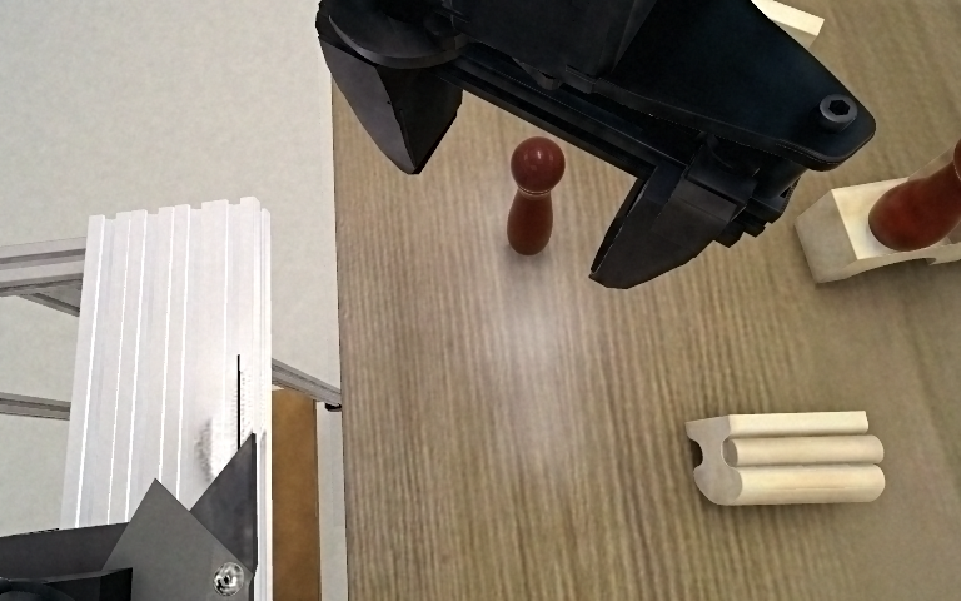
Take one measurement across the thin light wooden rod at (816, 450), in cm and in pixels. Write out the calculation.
Physical size ~ 4.9 cm
Opposite edges: (727, 453), (883, 448)
Size in pixels = sqrt((883 - 727)**2 + (453 - 448)**2) = 156 px
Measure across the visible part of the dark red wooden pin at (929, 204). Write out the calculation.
Physical size ~ 2.2 cm
Opposite edges: (912, 180), (950, 232)
Size in pixels = sqrt((950 - 912)**2 + (232 - 180)**2) = 64 px
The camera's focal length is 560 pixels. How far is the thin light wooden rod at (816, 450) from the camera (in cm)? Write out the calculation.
Distance from the camera = focal length * physical size / size in pixels = 560 * 4.9 / 156 = 17.6 cm
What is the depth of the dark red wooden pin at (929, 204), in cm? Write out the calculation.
Distance from the camera = focal length * physical size / size in pixels = 560 * 2.2 / 64 = 19.2 cm
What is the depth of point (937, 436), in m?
0.22
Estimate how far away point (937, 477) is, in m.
0.21
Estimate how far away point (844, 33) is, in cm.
26.9
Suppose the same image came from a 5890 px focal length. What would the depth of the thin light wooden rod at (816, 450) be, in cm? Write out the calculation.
Distance from the camera = focal length * physical size / size in pixels = 5890 * 4.9 / 156 = 185.0 cm
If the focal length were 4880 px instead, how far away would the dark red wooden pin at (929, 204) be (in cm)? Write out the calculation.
Distance from the camera = focal length * physical size / size in pixels = 4880 * 2.2 / 64 = 167.8 cm
